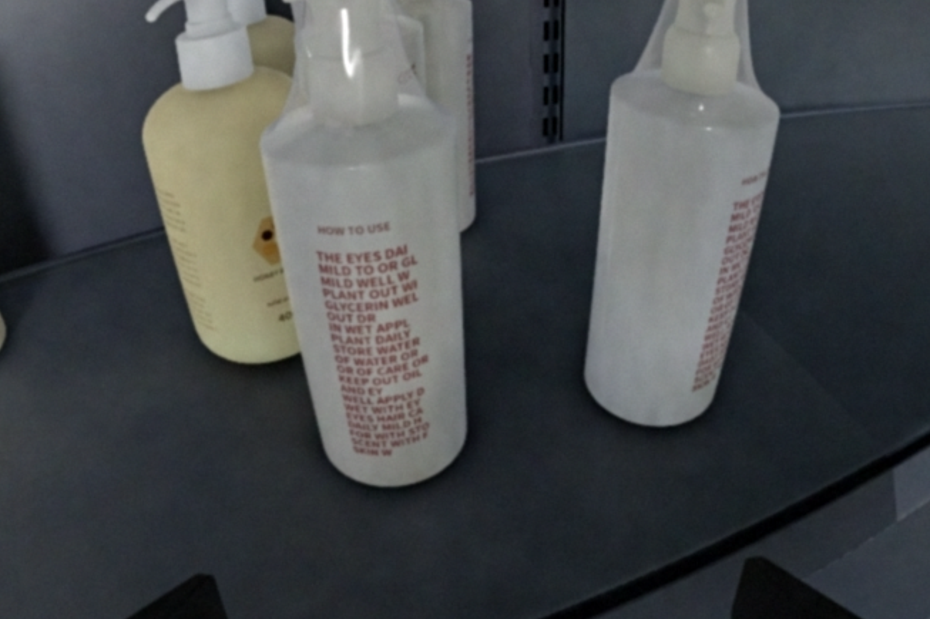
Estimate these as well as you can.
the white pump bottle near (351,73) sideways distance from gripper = left by 3.4 cm
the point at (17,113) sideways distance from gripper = left by 27.9 cm
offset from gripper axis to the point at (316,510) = left by 6.2 cm, down by 7.6 cm
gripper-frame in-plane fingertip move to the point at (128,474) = left by 14.7 cm, down by 7.4 cm
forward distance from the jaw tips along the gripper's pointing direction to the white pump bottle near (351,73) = 10.5 cm
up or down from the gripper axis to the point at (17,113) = up
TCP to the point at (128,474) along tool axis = 13.4 cm
